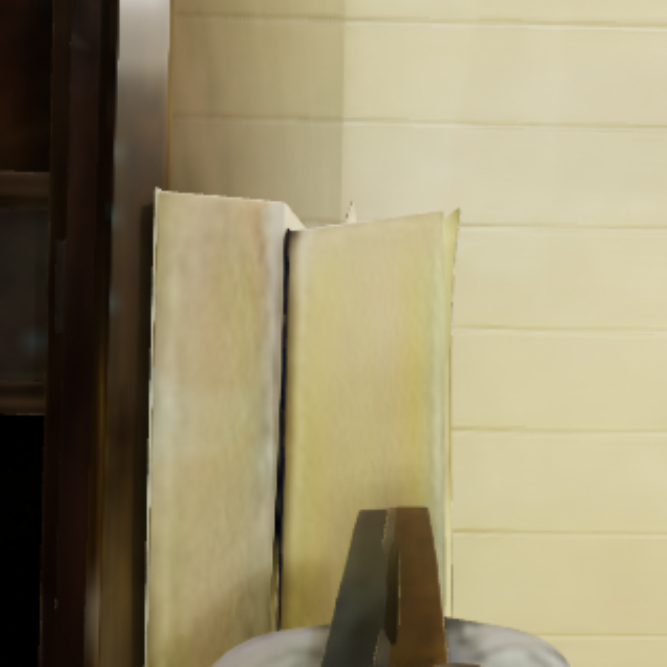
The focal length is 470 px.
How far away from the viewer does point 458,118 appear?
1.194 ft

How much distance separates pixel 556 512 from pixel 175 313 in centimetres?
38.0

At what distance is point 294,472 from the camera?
92mm

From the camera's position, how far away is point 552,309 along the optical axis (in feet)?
1.182

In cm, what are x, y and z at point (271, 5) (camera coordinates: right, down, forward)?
(-1.8, -11.5, 16.3)

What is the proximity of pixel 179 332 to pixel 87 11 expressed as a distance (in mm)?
67

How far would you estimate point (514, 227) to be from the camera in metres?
0.363

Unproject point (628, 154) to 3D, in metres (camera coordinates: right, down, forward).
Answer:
(0.247, -0.150, 0.343)

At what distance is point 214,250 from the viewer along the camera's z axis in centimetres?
9.3

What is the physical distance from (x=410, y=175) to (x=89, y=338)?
1.059 feet

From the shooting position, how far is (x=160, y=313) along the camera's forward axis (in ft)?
0.312

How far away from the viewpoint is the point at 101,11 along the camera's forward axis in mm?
98

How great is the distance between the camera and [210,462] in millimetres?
95

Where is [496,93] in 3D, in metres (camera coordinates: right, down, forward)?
(0.140, -0.199, 0.358)

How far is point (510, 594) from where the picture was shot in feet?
1.242
